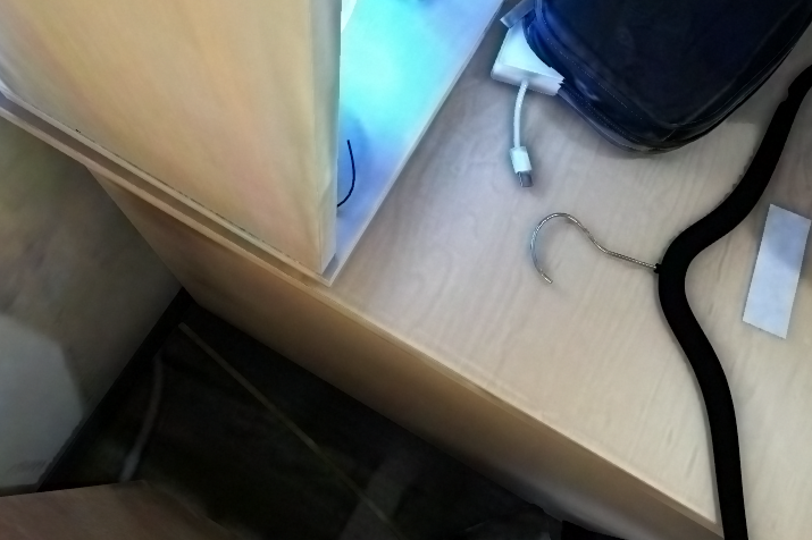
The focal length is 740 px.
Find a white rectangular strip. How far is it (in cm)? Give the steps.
Pixel: (779, 269)
Opposite edges: (755, 266), (799, 276)
Size in pixels = sqrt((799 - 755)^2 + (276 - 266)^2) = 45 px
True size ≈ 3.1 cm
Distance from the camera = focal length * true size / size in pixels = 740 * 3.1 / 45 = 51.0 cm
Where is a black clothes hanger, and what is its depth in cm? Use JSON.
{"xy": [670, 286], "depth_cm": 48.9}
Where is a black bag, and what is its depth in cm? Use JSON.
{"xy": [629, 34], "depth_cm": 50.1}
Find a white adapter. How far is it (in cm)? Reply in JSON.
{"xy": [510, 61], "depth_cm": 51.8}
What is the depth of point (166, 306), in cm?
116.9
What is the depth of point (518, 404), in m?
0.460
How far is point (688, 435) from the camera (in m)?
0.461
